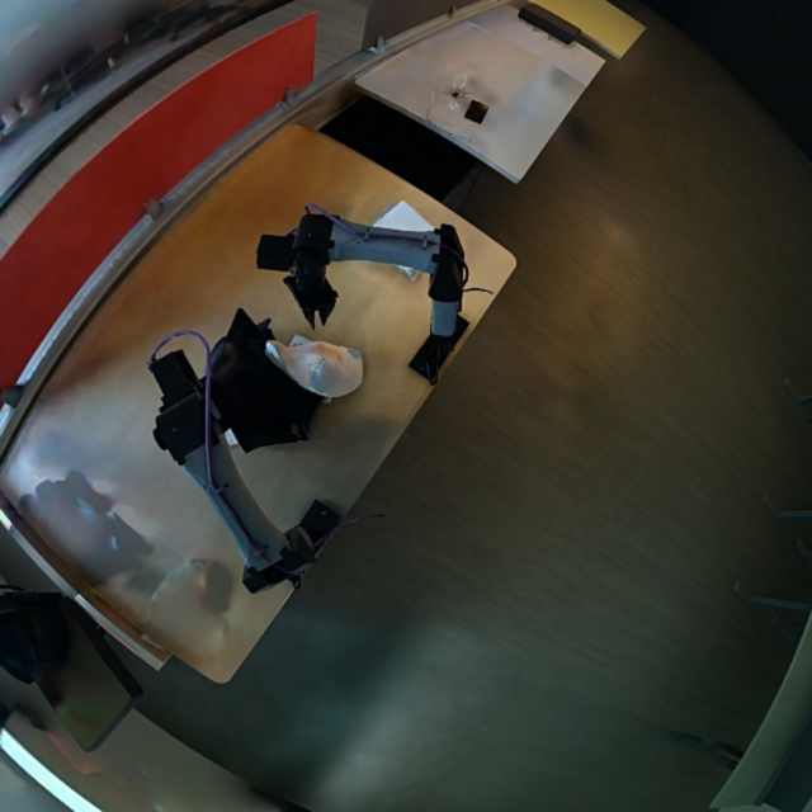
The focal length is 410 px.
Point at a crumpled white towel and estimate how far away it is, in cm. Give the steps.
Pixel: (327, 359)
Edge pixels: (307, 390), (319, 341)
Size in pixels = sqrt((319 - 307)**2 + (390 - 341)**2) = 50 px
Real size ~ 12.2 cm
Distance = focal length * real size / size in pixels = 410 * 12.2 / 50 = 100.0 cm
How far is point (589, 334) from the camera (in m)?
2.09
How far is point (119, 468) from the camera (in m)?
0.88
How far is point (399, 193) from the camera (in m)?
1.18
